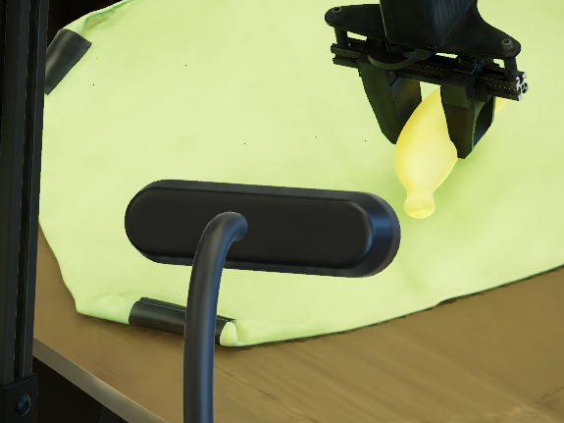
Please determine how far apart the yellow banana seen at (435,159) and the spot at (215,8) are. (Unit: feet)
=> 0.7
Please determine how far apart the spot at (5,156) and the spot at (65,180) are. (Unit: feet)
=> 1.4
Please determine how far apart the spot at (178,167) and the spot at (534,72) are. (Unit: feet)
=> 0.6
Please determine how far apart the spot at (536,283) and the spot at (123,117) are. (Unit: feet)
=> 0.8
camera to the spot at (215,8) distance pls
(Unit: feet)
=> 6.6
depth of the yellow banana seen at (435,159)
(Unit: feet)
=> 6.0
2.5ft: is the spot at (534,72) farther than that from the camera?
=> Yes
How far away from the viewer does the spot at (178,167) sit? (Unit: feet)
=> 6.3
